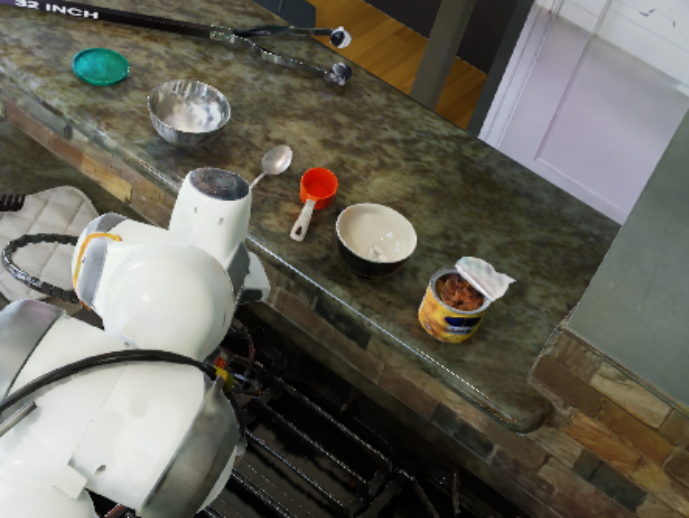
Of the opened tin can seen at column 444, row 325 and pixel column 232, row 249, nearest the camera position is pixel column 232, row 249.
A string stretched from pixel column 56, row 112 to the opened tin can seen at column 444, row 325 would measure 0.68 m.
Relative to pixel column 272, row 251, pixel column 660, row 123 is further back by 1.45 m.
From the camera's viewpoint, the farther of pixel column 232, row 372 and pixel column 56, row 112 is pixel column 56, row 112.
